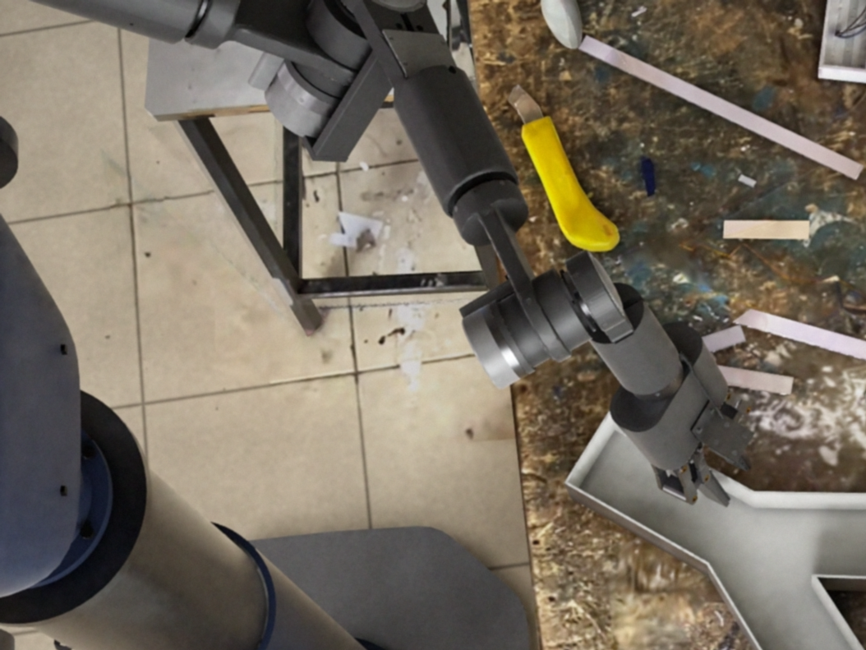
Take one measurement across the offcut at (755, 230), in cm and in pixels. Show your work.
Real size ≈ 7.3 cm
Opposite edges: (724, 230), (809, 230)
Size in pixels = 809 - 724 = 85 px
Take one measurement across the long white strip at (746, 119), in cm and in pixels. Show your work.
Real size ≈ 27.7 cm
Opposite edges: (582, 42), (859, 173)
Size in pixels = √((859 - 582)² + (173 - 42)²) = 306 px
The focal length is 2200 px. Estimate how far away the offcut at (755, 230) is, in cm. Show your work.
Distance = focal length · real size / size in pixels = 2200 · 7.3 / 85 = 188.9 cm
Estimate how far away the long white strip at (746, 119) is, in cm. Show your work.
Distance = focal length · real size / size in pixels = 2200 · 27.7 / 306 = 199.2 cm
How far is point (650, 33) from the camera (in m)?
1.975
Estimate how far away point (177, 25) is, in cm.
161.4
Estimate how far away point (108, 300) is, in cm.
302.7
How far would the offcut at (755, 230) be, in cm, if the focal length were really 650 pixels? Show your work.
Distance = focal length · real size / size in pixels = 650 · 7.3 / 85 = 55.8 cm
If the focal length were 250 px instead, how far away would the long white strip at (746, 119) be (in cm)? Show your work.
Distance = focal length · real size / size in pixels = 250 · 27.7 / 306 = 22.6 cm
